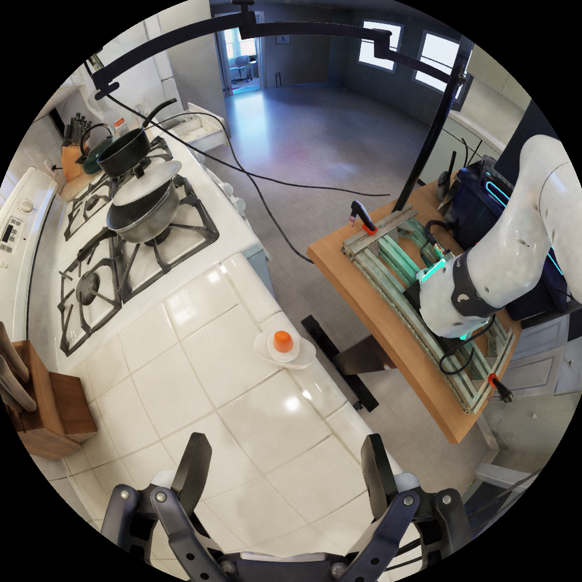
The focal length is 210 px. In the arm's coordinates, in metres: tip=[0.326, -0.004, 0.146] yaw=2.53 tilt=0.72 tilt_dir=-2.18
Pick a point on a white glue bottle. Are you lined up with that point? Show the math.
White glue bottle: pixel (303, 351)
Spot straight below the gripper: (288, 402)
Gap right in the image: about 0.014 m
Gap up in the image: about 0.055 m
Image right, in the arm's axes = (cos(yaw), sin(yaw)) = (cos(2.53), sin(2.53)) = (-0.819, 0.574)
Image up, in the arm's axes = (-sin(yaw), cos(yaw)) = (-0.574, -0.819)
Move = gap right * image right + gap up * image up = 0.014 * (-0.819, 0.574) + 0.055 * (-0.574, -0.819) = (-0.043, -0.037) m
Target = tip + move = (0.326, -0.004) + (-0.043, -0.037) = (0.283, -0.041) m
Distance to move = sqrt((-0.043)^2 + (-0.037)^2) = 0.057 m
Lined up (within 0.02 m)? 0.057 >= 0.02, so no
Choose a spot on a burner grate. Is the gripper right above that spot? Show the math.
Burner grate: pixel (192, 199)
Spot straight below the gripper: (288, 402)
Gap right in the image: about -0.202 m
Gap up in the image: about 0.357 m
Image right, in the arm's axes = (cos(yaw), sin(yaw)) = (cos(2.53), sin(2.53)) = (-0.819, 0.574)
Image up, in the arm's axes = (-sin(yaw), cos(yaw)) = (-0.574, -0.819)
Move = gap right * image right + gap up * image up = -0.202 * (-0.819, 0.574) + 0.357 * (-0.574, -0.819) = (-0.039, -0.408) m
Target = tip + move = (0.326, -0.004) + (-0.039, -0.408) = (0.287, -0.412) m
Distance to move = sqrt((-0.039)^2 + (-0.408)^2) = 0.410 m
Lined up (within 0.02 m)? 0.410 >= 0.02, so no
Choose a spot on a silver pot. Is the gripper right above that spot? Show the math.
Silver pot: pixel (159, 215)
Spot straight below the gripper: (288, 402)
Gap right in the image: about -0.220 m
Gap up in the image: about 0.267 m
Image right, in the arm's axes = (cos(yaw), sin(yaw)) = (cos(2.53), sin(2.53)) = (-0.819, 0.574)
Image up, in the arm's axes = (-sin(yaw), cos(yaw)) = (-0.574, -0.819)
Move = gap right * image right + gap up * image up = -0.220 * (-0.819, 0.574) + 0.267 * (-0.574, -0.819) = (0.027, -0.345) m
Target = tip + move = (0.326, -0.004) + (0.027, -0.345) = (0.353, -0.349) m
Distance to move = sqrt(0.027^2 + (-0.345)^2) = 0.346 m
Lined up (within 0.02 m)? 0.346 >= 0.02, so no
